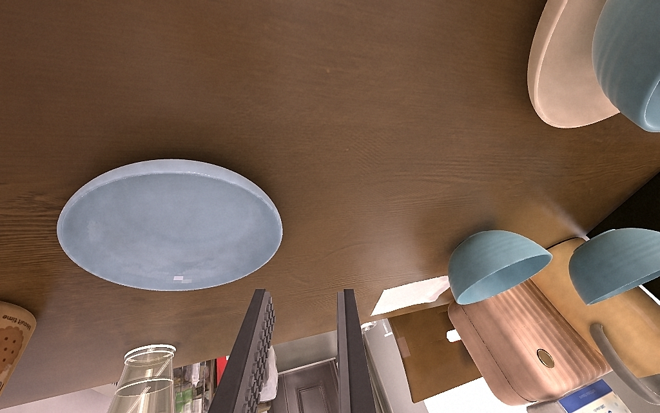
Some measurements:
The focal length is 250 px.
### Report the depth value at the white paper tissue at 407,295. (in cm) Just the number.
51.4

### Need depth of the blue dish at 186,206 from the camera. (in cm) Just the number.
19.5

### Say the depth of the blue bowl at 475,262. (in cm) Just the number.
34.2

